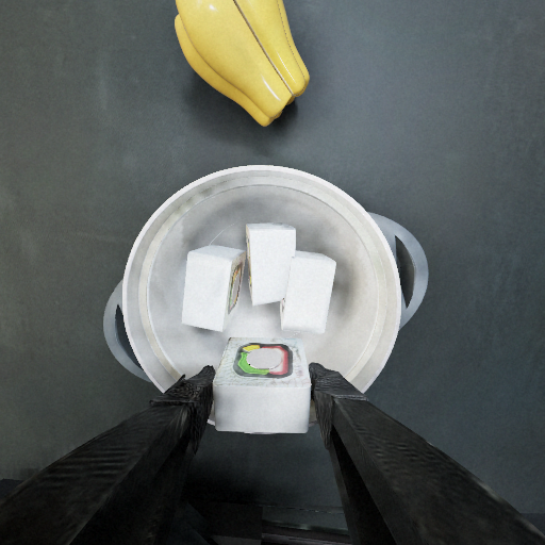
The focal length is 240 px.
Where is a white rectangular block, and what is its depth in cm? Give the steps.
Pixel: (269, 378)
Edge pixels: (212, 385), (310, 385)
Size in pixels = 310 - 212 = 98 px
True size ≈ 3.8 cm
Distance = focal length * true size / size in pixels = 240 * 3.8 / 98 = 9.3 cm
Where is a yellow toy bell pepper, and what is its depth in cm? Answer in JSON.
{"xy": [230, 69], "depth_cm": 10.5}
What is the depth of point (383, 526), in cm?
6.4
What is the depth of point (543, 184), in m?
0.15
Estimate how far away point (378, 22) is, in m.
0.13
